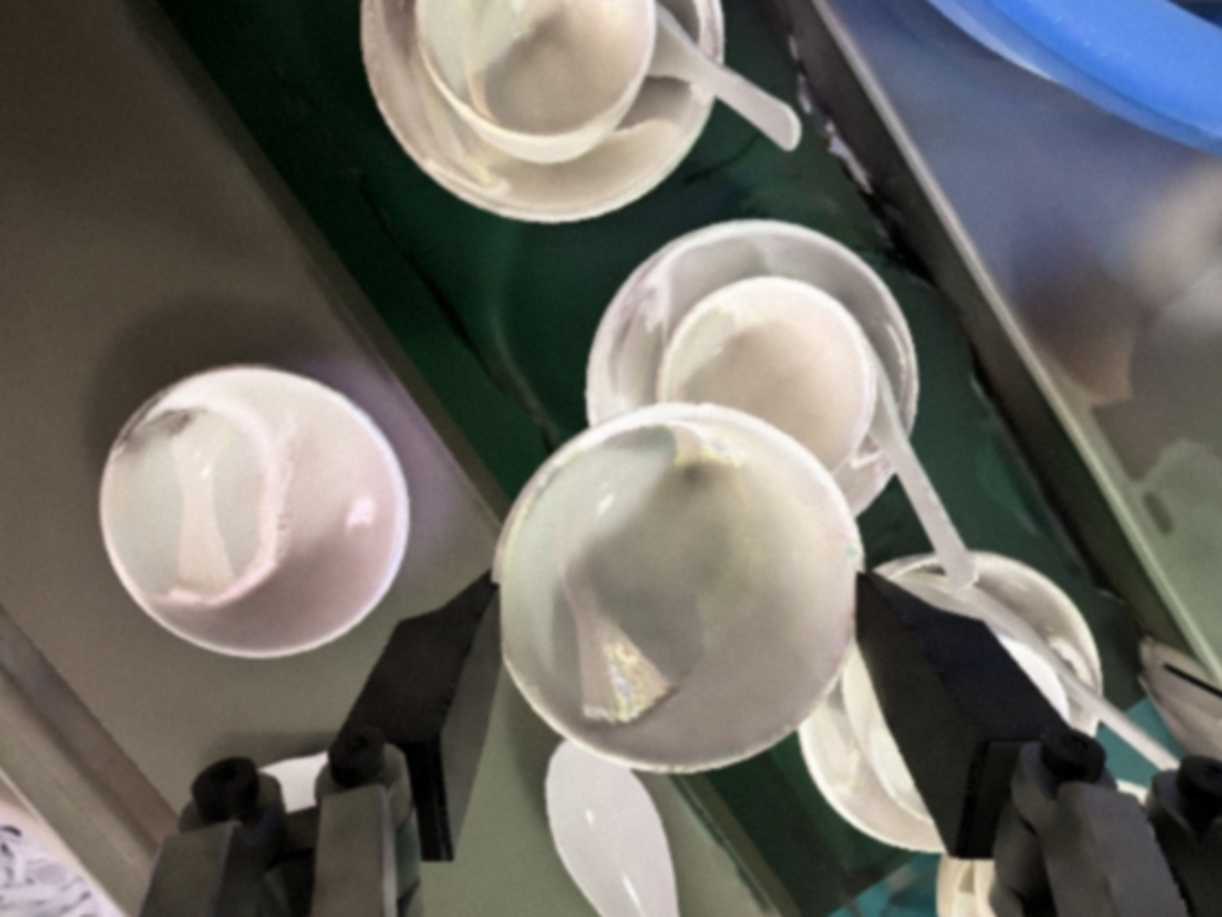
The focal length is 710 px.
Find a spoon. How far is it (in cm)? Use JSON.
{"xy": [886, 426], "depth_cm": 24.6}
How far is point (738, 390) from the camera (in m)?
0.277
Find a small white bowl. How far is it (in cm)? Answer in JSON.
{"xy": [233, 521], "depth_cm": 23.5}
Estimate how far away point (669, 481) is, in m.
0.173
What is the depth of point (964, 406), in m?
0.299
